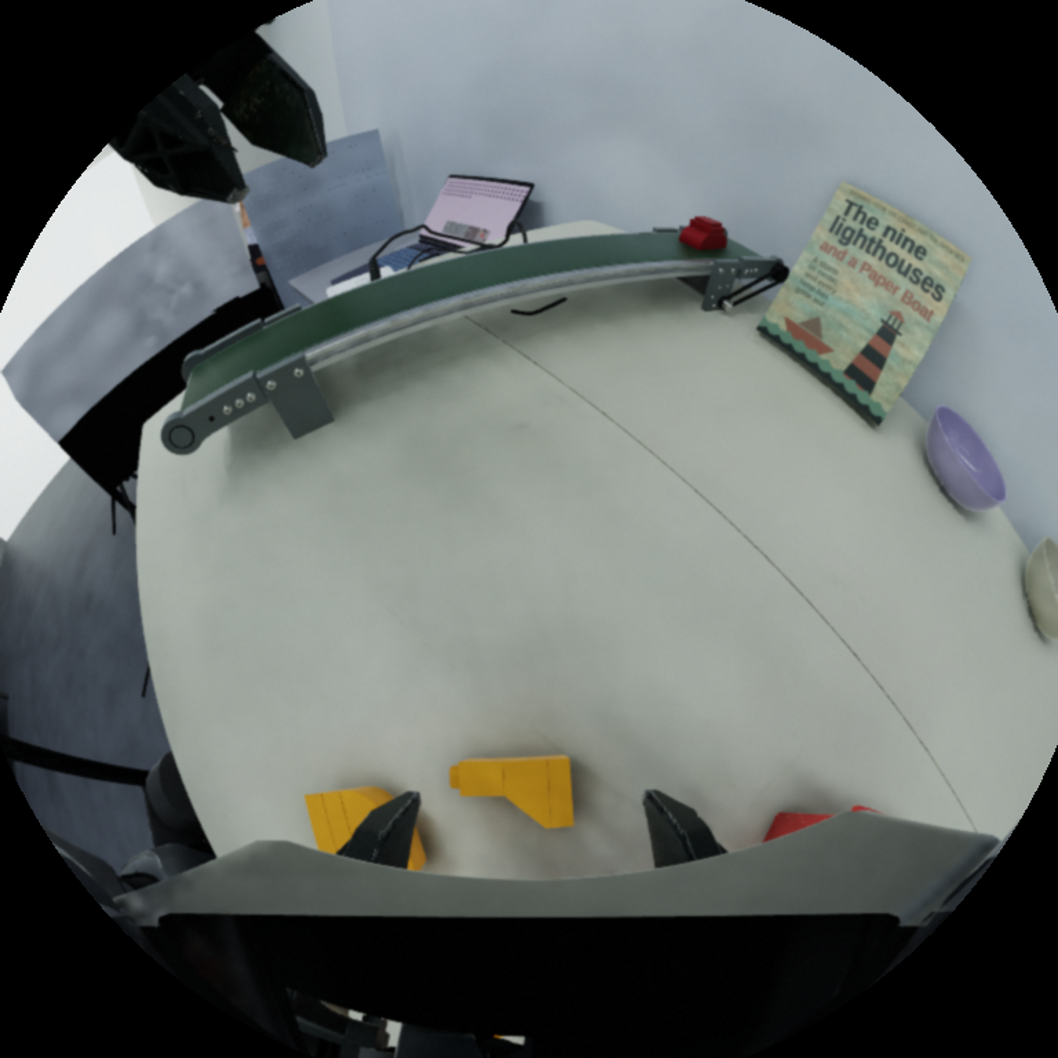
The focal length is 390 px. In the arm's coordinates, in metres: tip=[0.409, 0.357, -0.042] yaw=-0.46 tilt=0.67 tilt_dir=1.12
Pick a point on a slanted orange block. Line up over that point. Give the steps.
Slanted orange block: at (537, 785)
Spot straight below the gripper: (533, 784)
Offset right in the image ≈ 0.002 m
Offset up in the image ≈ 0.000 m
Image right, in the arm's axes = (cos(yaw), sin(yaw)) = (cos(-0.46), sin(-0.46)) = (0.896, -0.444)
Image up, in the arm's axes = (-sin(yaw), cos(yaw)) = (0.444, 0.896)
Move = offset right × image right + offset up × image up = 0.002 × (0.896, -0.444) + 0.000 × (0.444, 0.896) = (0.002, -0.001) m
New position = tip + move = (0.409, 0.357) + (0.002, -0.001) = (0.411, 0.356) m
Length of the move = √(0.002² + (-0.001)²) = 0.002 m
Lined up to begin with (within 0.02 m)? 0.002 < 0.02, so yes
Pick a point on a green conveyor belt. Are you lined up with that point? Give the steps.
Green conveyor belt: at (273, 354)
Spot straight below the gripper: (533, 784)
Offset right in the image ≈ -0.198 m
Offset up in the image ≈ 0.257 m
Image right, in the arm's axes = (cos(yaw), sin(yaw)) = (cos(-0.46), sin(-0.46)) = (0.896, -0.444)
Image up, in the arm's axes = (-sin(yaw), cos(yaw)) = (0.444, 0.896)
Move = offset right × image right + offset up × image up = -0.198 × (0.896, -0.444) + 0.257 × (0.444, 0.896) = (-0.063, 0.318) m
New position = tip + move = (0.409, 0.357) + (-0.063, 0.318) = (0.346, 0.675) m
Length of the move = √((-0.063)² + 0.318²) = 0.324 m
Lined up (within 0.02 m)? 0.324 ≥ 0.02, so no
